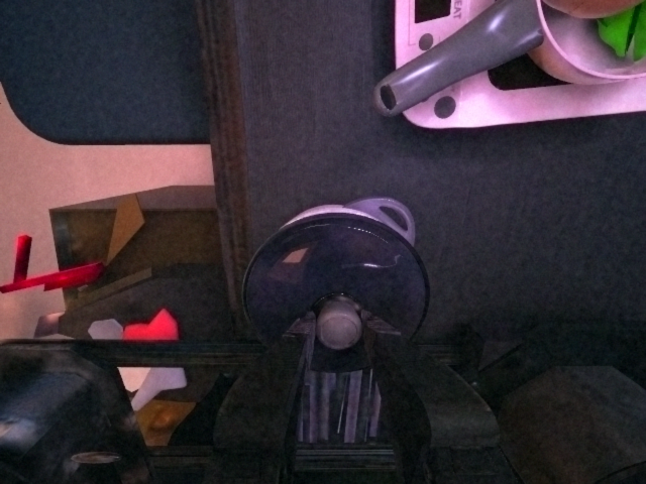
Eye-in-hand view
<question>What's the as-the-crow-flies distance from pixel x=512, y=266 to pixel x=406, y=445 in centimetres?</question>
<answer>21.7</answer>
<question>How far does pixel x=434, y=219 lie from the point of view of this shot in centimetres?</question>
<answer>22.4</answer>
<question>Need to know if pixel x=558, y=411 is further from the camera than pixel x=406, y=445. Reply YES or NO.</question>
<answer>YES</answer>
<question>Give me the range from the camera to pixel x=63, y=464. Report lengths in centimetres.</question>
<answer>22.1</answer>
